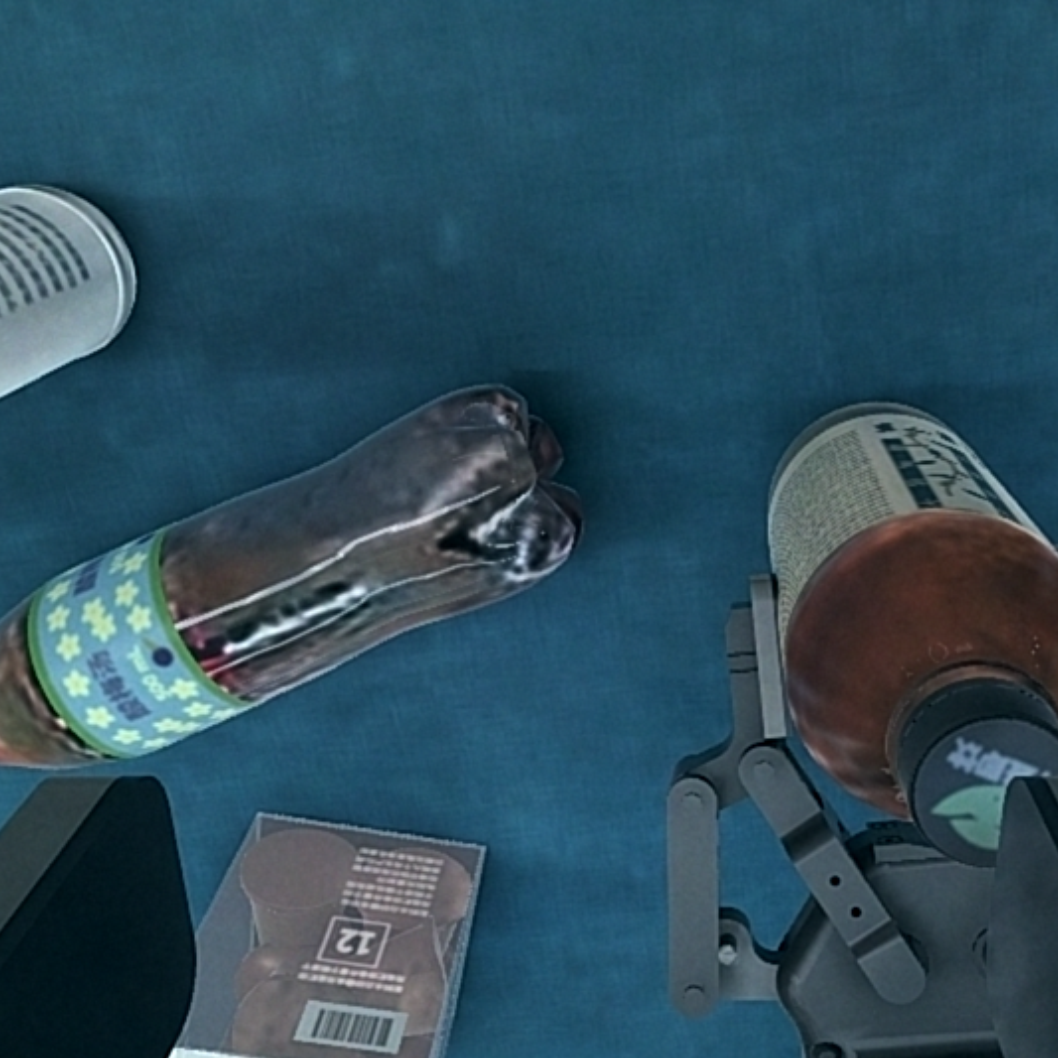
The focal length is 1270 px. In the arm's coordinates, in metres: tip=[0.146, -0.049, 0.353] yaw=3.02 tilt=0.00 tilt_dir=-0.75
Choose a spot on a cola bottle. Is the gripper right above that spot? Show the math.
Cola bottle: pixel (354, 519)
Going straight down, the gripper lands at: (657, 238)
Offset right in the image ≈ -0.083 m
Offset up in the image ≈ -0.068 m
Image right, in the arm's axes = (cos(yaw), sin(yaw)) = (cos(3.02), sin(3.02)) = (-0.993, 0.121)
Image up, in the arm's axes = (-sin(yaw), cos(yaw)) = (-0.121, -0.993)
Move = offset right · image right + offset up · image up = -0.083 · (-0.993, 0.121) + (-0.068) · (-0.121, -0.993) = (0.091, 0.057) m
Goal = tip + move = (0.146, -0.049) + (0.091, 0.057) = (0.237, 0.008) m
Distance to move = √(0.091² + 0.057²) = 0.107 m
Lined up (within 0.02 m)? 0.107 ≥ 0.02, so no
